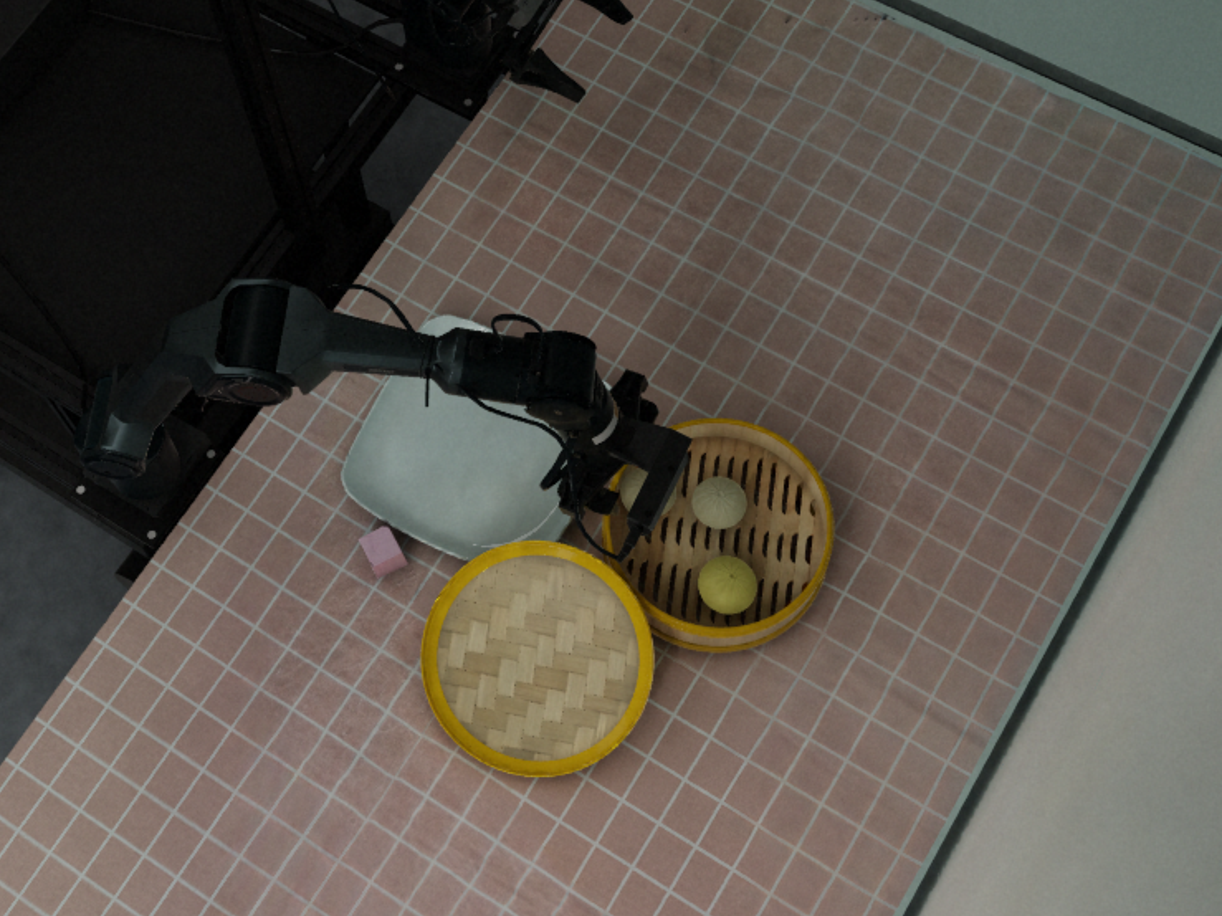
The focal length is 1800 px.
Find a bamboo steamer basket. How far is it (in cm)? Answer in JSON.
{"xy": [782, 458], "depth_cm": 179.1}
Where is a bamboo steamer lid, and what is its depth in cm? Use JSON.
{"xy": [529, 688], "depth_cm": 173.2}
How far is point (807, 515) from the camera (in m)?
1.766
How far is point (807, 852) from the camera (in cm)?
166.0
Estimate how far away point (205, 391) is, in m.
1.518
